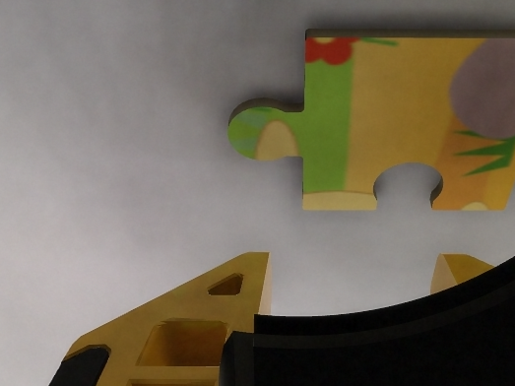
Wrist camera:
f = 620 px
Q: Exercise: find the lateral displacement from the fingertips to the spot at [473, 51]. I need it in centimeters.
A: 1.9 cm right
Q: How far does the TCP still need to travel forward to reach the level of the spot at [369, 105], in centimeters?
A: 1.8 cm
Q: How far across, left or right, is the spot at [369, 105] from the jaws, in centimeters?
A: 0.3 cm right
